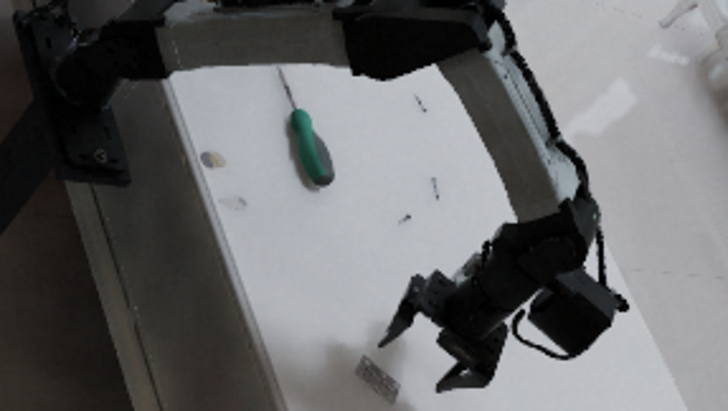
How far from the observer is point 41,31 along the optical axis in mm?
1439

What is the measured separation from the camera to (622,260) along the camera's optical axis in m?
2.82

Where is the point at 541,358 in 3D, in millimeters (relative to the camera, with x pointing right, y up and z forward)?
(218, -189, 1691)

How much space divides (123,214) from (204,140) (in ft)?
0.59

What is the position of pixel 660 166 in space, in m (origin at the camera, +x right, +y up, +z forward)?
(0.678, 0.089, 3.162)

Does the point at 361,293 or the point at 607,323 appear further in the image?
the point at 361,293

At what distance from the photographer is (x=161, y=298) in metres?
1.59

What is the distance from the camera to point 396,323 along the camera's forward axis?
4.585 feet

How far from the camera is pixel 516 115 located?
1.24 meters

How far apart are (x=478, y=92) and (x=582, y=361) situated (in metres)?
0.61

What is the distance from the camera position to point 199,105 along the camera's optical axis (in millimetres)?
1572

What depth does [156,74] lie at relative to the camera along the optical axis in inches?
52.77

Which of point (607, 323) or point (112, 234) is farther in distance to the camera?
point (112, 234)

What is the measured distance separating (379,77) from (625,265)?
1670 millimetres

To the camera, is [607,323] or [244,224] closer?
[607,323]

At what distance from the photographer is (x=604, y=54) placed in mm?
3318

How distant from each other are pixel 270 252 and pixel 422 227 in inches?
10.42
